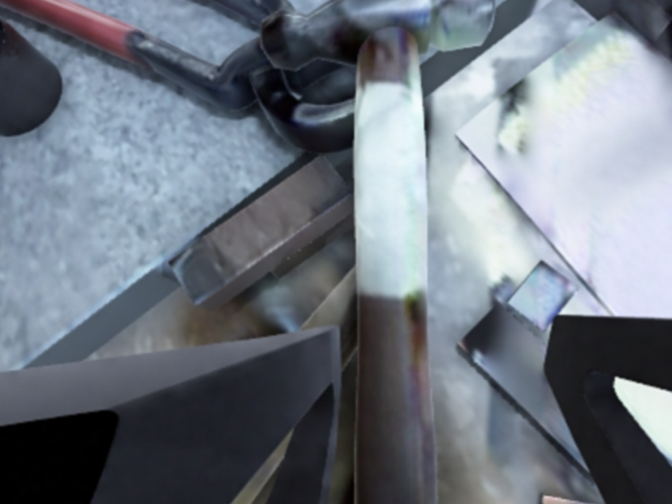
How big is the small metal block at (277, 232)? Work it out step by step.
Actual size ~ 7.3 cm
Opposite edges: (187, 295), (346, 184)
Size in the image = sqrt((346 - 187)**2 + (295 - 184)**2) = 194 px
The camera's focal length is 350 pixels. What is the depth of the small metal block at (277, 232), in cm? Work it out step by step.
Distance = focal length * actual size / size in the image = 350 * 7.3 / 194 = 13.2 cm
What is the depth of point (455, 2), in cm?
10.8
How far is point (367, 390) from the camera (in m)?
0.115
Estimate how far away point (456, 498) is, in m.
0.143
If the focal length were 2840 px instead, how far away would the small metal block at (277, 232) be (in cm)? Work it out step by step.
Distance = focal length * actual size / size in the image = 2840 * 7.3 / 194 = 106.9 cm
